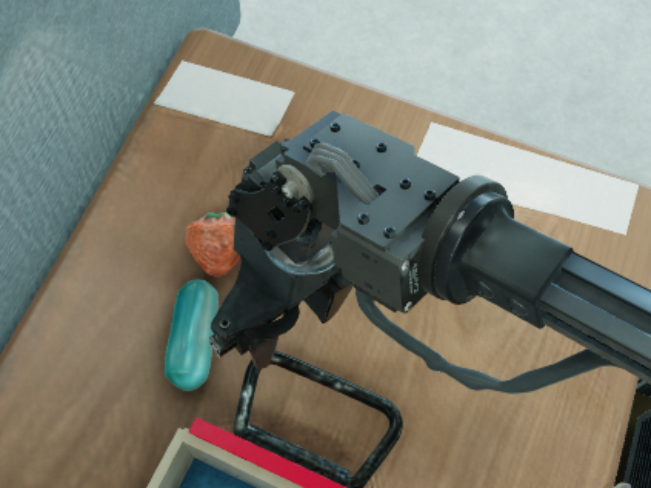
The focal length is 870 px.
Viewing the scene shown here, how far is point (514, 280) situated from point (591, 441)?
311mm

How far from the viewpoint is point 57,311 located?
0.593 metres

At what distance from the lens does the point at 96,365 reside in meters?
0.580

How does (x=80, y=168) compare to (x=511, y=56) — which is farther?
(x=511, y=56)

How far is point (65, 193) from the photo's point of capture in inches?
23.64

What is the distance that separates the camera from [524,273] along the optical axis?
0.299 m

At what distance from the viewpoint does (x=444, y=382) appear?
579 mm

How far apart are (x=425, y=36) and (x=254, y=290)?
110.8 cm

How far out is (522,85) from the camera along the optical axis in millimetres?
1439

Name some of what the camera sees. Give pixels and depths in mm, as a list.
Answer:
- teal capsule (191, 330): 563 mm

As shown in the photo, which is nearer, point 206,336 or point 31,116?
point 31,116

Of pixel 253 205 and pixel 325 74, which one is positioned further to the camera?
pixel 325 74

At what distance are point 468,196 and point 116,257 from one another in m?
0.358

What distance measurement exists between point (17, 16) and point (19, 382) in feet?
0.787

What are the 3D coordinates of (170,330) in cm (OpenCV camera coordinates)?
(-10.2, 5.6, 59.0)

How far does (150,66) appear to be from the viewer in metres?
0.653

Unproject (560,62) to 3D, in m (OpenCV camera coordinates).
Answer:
(0.405, -0.311, 1.458)

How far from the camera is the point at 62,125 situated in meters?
0.557
